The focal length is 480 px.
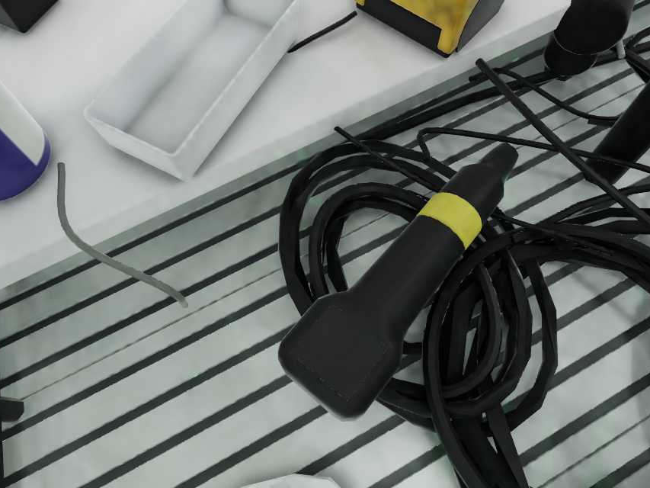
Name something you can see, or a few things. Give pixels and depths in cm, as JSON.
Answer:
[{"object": "coiled black cables", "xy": [327, 206], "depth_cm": 29.6}, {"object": "white tray", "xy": [206, 45], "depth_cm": 29.8}]

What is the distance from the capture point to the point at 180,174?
24.9 cm

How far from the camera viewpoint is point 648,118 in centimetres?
27.8

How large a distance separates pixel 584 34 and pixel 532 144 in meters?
0.085

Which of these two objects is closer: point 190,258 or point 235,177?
point 235,177

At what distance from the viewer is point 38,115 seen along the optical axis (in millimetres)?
282

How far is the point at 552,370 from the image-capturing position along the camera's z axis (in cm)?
27.3

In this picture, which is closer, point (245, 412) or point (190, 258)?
point (245, 412)

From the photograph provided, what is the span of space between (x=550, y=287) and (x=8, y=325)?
34.4cm

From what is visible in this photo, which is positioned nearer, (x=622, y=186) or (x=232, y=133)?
(x=232, y=133)

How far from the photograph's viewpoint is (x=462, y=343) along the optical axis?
0.280 m

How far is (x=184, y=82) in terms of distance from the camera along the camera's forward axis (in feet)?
0.938

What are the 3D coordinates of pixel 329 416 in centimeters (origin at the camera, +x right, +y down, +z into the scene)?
(0.2, 9.9, 27.7)

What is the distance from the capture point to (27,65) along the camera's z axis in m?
0.299

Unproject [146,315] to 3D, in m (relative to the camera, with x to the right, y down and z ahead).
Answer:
(-0.115, 0.046, 0.308)

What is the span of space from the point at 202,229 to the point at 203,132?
9.7 cm

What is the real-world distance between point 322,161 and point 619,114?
8.86 inches

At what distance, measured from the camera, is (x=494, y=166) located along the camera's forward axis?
11.19 inches
